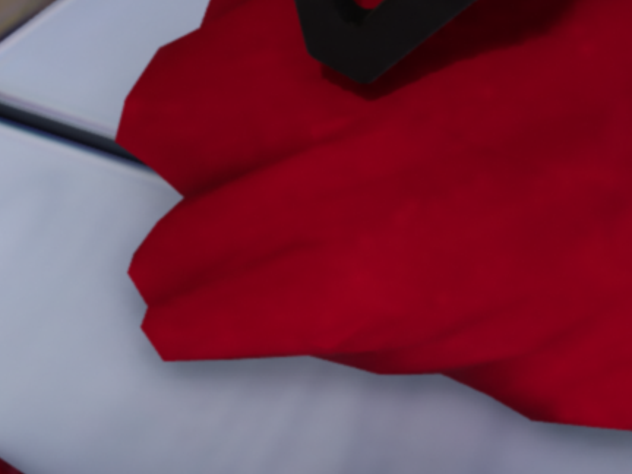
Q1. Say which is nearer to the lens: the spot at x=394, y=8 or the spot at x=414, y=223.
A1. the spot at x=394, y=8

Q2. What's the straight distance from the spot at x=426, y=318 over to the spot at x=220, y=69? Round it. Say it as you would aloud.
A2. eight centimetres

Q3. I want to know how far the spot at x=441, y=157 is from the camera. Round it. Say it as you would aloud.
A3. seventeen centimetres

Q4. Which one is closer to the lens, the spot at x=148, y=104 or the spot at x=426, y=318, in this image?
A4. the spot at x=426, y=318

